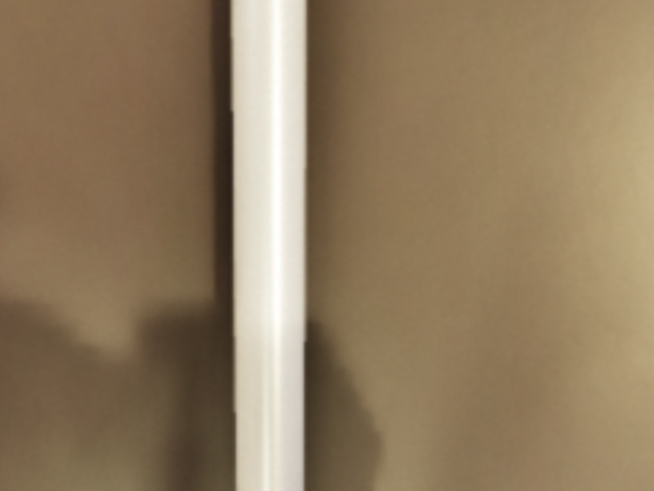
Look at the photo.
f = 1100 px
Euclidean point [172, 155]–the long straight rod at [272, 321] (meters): 0.027
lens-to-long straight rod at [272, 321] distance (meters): 0.148
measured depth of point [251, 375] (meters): 0.150
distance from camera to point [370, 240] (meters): 0.156
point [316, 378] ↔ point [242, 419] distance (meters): 0.013
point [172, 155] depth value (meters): 0.153
